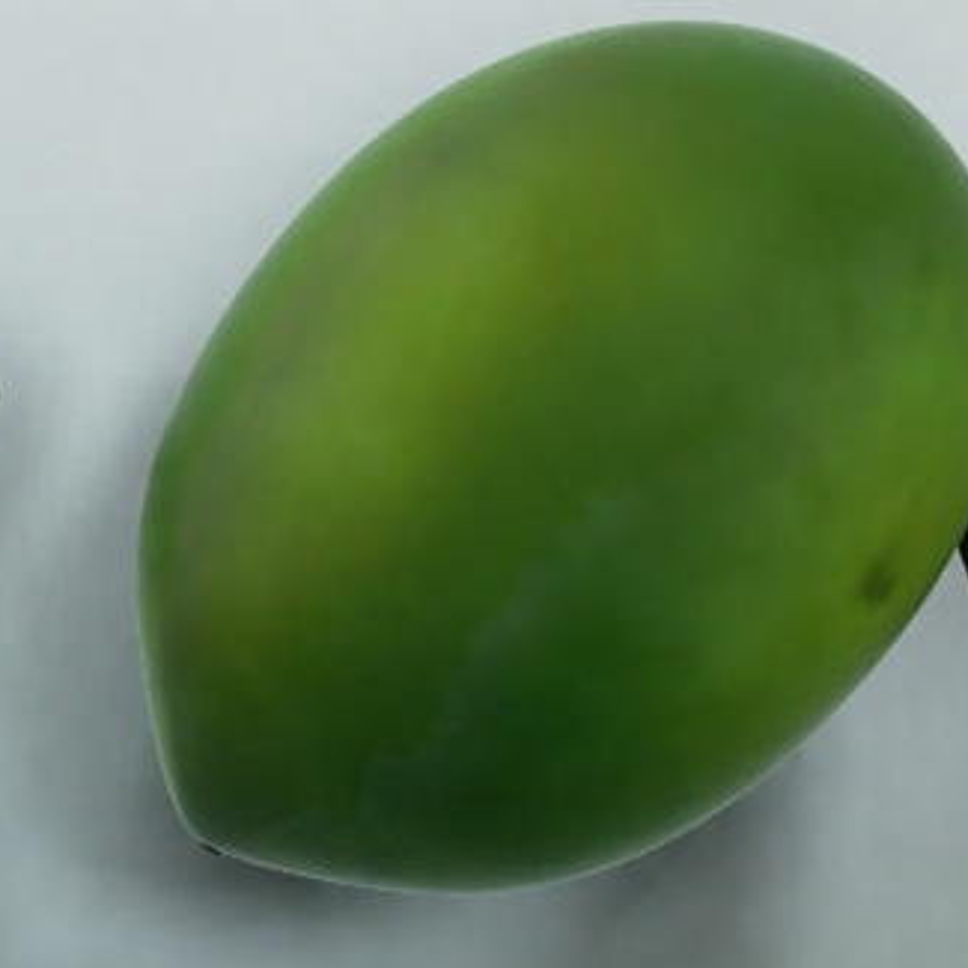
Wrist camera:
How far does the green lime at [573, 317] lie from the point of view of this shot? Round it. It's about 8 cm away.
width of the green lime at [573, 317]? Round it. It's about 8 cm across.
